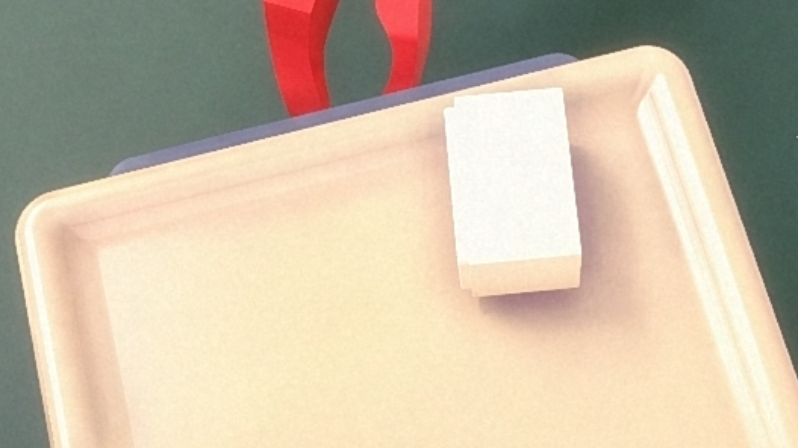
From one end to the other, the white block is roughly three centimetres.
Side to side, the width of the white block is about two centimetres.
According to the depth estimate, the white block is twenty-six centimetres from the camera.
